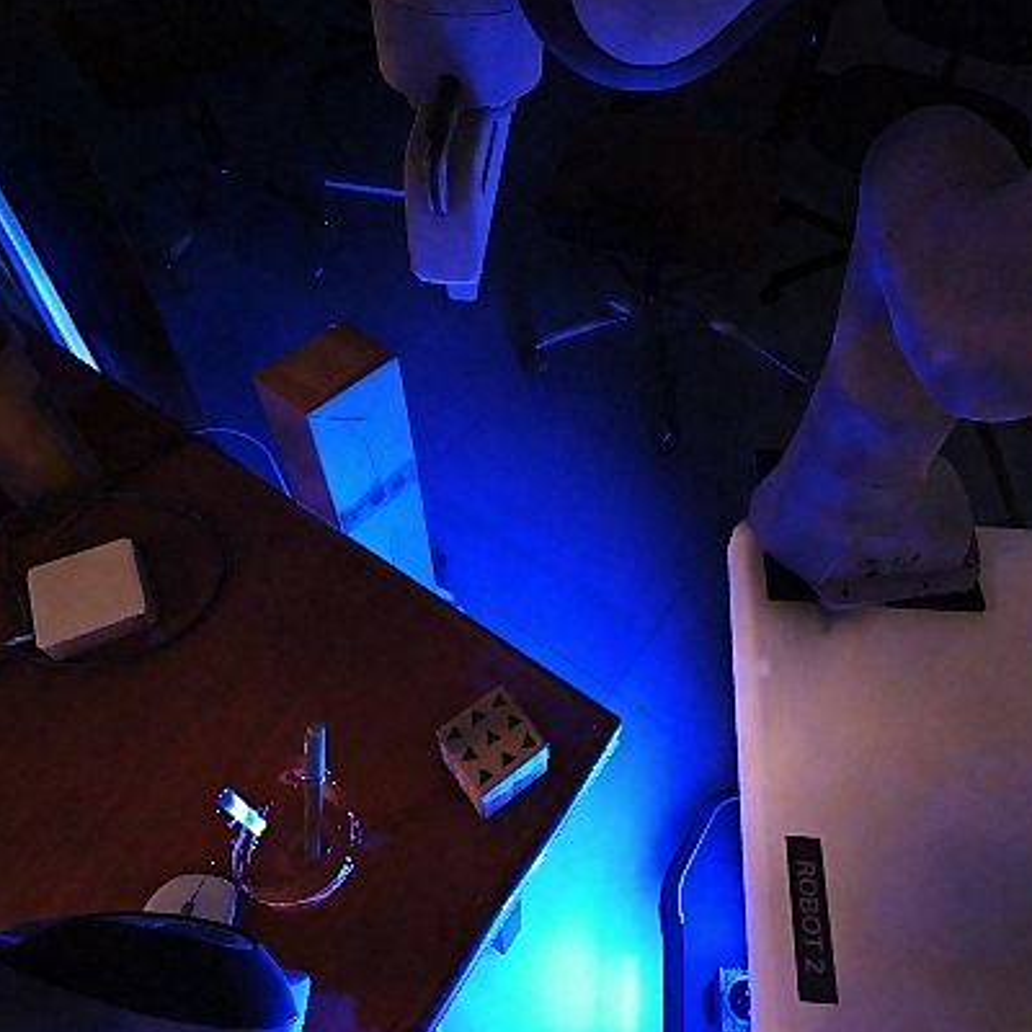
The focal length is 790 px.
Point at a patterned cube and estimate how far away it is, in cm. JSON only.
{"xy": [499, 746], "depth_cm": 55.7}
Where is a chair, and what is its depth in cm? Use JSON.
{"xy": [728, 205], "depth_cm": 159.7}
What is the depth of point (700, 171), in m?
1.67
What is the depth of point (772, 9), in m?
0.31
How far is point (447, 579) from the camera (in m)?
1.54
